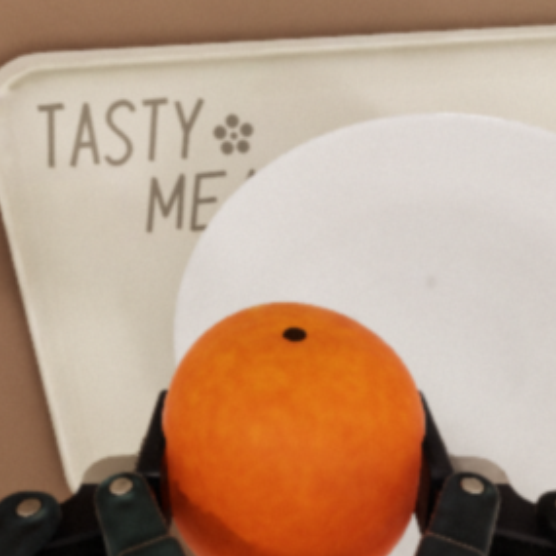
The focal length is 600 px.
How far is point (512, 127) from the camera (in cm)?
20.7
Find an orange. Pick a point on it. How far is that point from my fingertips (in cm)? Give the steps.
Where the fingertips would meet: pixel (290, 407), depth ≈ 18.3 cm
Orange: pixel (336, 443), depth ≈ 13.2 cm
Forward = object depth - fingertip depth = 13.2 - 18.3 = -5.1 cm
Right of the fingertips ≈ 0.9 cm
Down from the fingertips ≈ -0.3 cm
Distance = √(forward² + right² + down²) = √((-5.1)² + 0.9² + (-0.3)²) = 5.2 cm
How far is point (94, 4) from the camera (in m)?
0.266
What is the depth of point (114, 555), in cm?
11.5
